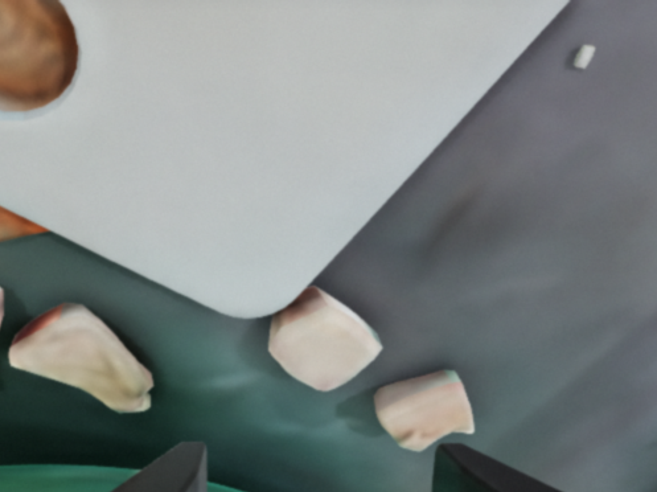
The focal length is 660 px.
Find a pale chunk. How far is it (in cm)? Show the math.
Location: (329, 333)
Edges: (287, 372), (350, 309)
Apparent size = sqrt((350 - 287)^2 + (372 - 309)^2) = 89 px
Real size ≈ 2.2 cm
Depth = focal length * real size / apparent size = 660 * 2.2 / 89 = 16.3 cm
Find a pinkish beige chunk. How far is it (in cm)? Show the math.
Location: (423, 404)
Edges: (382, 425), (466, 397)
Apparent size = sqrt((466 - 382)^2 + (425 - 397)^2) = 89 px
Real size ≈ 2.4 cm
Depth = focal length * real size / apparent size = 660 * 2.4 / 89 = 17.8 cm
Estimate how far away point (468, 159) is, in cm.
14.0
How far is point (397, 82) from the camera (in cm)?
12.0
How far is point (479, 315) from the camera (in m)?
0.170
